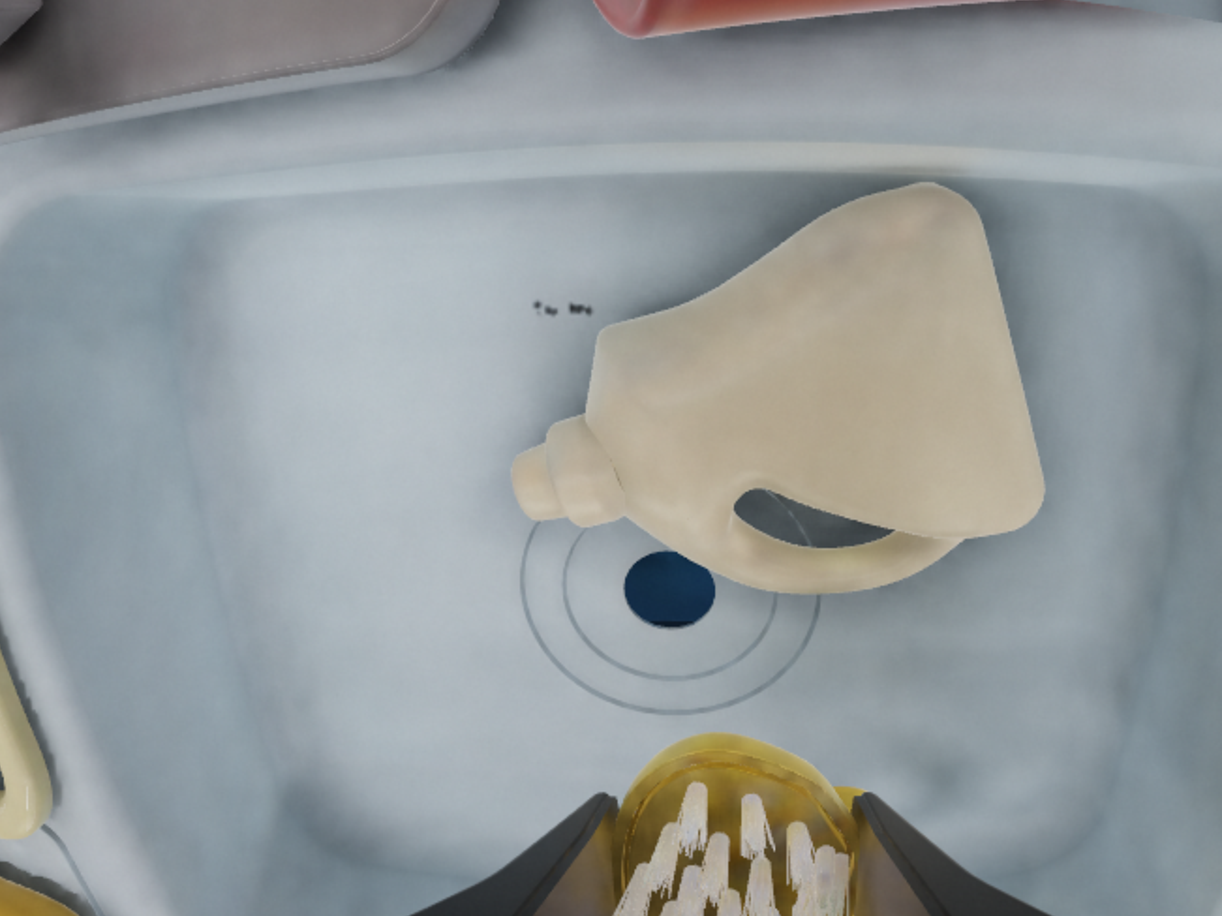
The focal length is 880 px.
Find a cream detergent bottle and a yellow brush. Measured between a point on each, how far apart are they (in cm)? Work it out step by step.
Cream detergent bottle: pixel (742, 381), depth ≈ 12.8 cm
Yellow brush: pixel (776, 879), depth ≈ 10.0 cm
Difference in the image plane ≈ 6.5 cm
Depth difference = 12.8 - 10.0 = 2.8 cm
Straight-line distance = √(difference in the image plane² + depth difference²) = √(6.5² + 2.8²) = 7.1 cm
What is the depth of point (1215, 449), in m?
0.139
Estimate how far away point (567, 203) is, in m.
0.146
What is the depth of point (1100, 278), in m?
0.151
